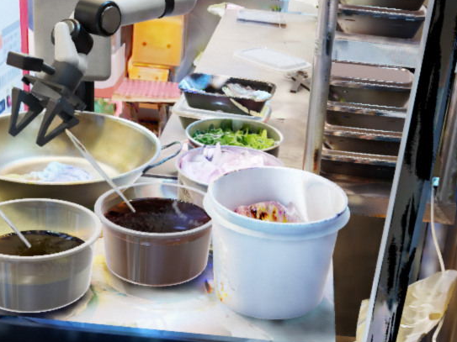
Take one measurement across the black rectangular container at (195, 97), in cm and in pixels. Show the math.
True size ~ 18.8 cm
Edge pixels: (178, 87), (268, 100)
Size in the image = sqrt((268 - 178)**2 + (100 - 87)**2) = 91 px
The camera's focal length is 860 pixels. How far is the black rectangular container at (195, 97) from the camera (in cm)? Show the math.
Depth = focal length * true size / size in the image = 860 * 18.8 / 91 = 177.7 cm
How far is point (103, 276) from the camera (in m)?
1.235
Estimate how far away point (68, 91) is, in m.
1.418
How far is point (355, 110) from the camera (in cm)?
159.1
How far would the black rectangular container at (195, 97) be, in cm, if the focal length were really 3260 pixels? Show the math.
Depth = focal length * true size / size in the image = 3260 * 18.8 / 91 = 673.5 cm
